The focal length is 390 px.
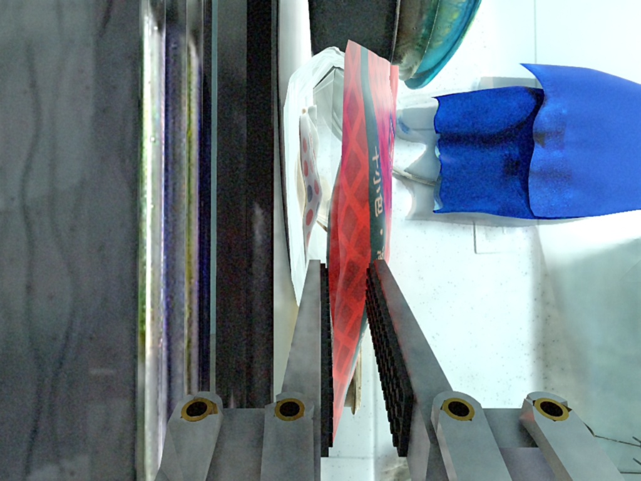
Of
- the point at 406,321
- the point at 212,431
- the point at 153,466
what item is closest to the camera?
the point at 212,431

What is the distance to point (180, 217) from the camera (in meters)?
0.250

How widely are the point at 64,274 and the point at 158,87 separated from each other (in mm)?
133

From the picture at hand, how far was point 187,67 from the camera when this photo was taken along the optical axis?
247 millimetres

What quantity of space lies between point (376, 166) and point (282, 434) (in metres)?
0.115

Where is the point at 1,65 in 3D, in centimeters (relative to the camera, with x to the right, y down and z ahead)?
(-20.8, -11.4, 25.7)

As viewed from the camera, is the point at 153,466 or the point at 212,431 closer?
the point at 212,431

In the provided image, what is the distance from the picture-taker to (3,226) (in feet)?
0.833

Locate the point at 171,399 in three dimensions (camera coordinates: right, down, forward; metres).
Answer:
(-0.093, 0.100, 0.248)

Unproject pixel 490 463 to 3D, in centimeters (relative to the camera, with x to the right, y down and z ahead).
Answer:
(2.9, 3.8, 6.7)

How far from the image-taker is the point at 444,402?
0.080 metres

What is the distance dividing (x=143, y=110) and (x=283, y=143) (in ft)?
0.300

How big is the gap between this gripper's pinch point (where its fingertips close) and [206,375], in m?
0.144

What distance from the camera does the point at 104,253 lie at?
0.823ft

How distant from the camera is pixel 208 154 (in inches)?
10.17

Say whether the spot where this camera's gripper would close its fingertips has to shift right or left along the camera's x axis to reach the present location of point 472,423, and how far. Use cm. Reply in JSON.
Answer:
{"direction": "right", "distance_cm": 1.8}

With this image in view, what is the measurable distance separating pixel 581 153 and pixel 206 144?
62.2 centimetres

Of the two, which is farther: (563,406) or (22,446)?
(22,446)

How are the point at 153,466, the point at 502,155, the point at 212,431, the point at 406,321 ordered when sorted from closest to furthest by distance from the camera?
the point at 212,431
the point at 406,321
the point at 153,466
the point at 502,155

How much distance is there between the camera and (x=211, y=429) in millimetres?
74

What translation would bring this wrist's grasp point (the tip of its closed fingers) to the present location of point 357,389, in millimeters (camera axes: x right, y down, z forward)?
(35, 165, 329)

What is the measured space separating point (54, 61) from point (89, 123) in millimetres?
47

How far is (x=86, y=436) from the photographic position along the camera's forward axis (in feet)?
0.815

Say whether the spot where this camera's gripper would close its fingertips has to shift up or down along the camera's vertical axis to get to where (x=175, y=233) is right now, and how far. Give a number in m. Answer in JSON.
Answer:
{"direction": "up", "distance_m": 0.023}

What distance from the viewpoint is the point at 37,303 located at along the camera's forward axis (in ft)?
0.826

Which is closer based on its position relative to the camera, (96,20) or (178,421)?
(178,421)

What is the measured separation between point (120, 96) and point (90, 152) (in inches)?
1.60
